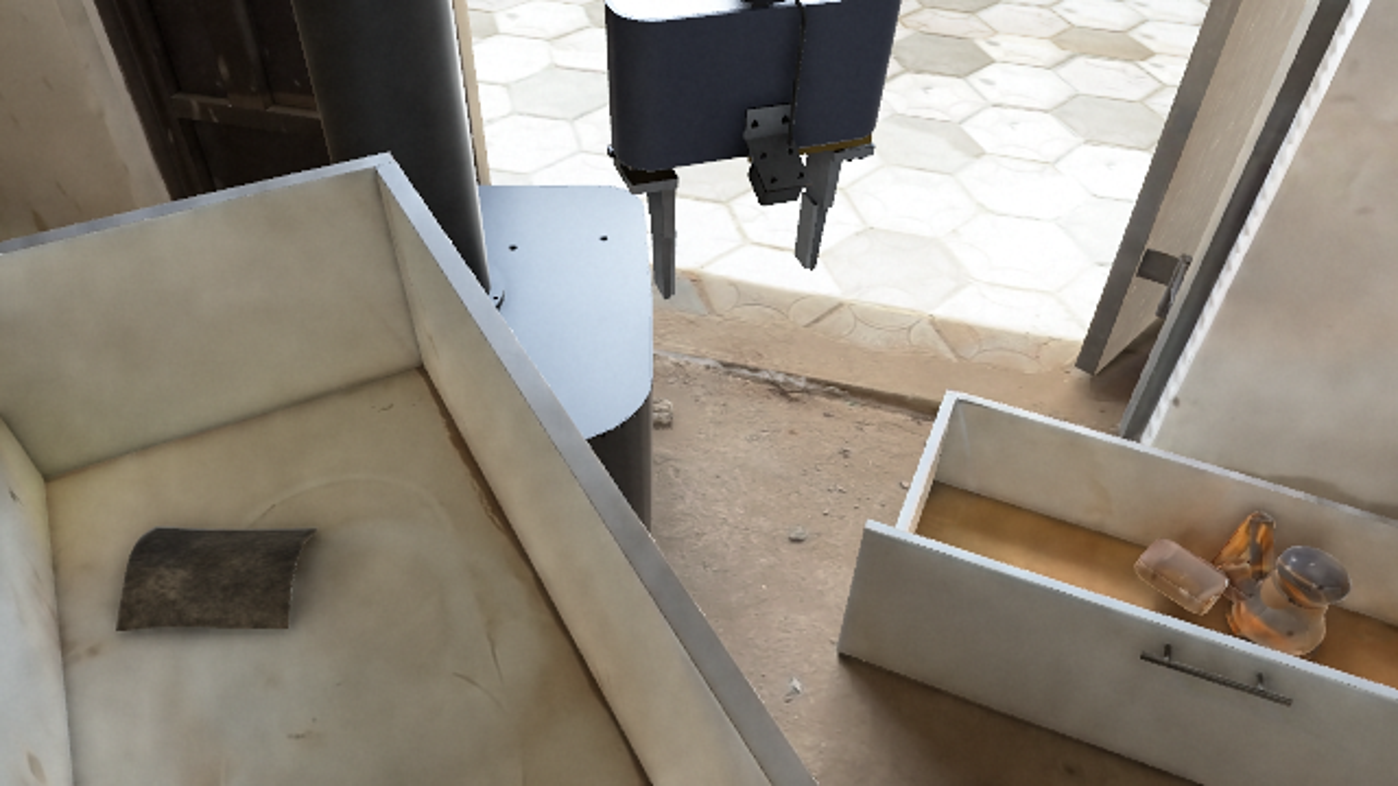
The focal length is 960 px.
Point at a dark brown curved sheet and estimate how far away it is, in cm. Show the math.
Location: (171, 573)
Endpoints: (125, 578), (292, 578)
Span in the image = 292 − 125 = 167 px
True span ≈ 12.8 cm
Distance from the camera = focal length × true span / span in the image = 960 × 12.8 / 167 = 73.6 cm
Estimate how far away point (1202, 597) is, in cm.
133.1
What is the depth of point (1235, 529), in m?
1.417
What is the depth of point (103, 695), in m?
0.671
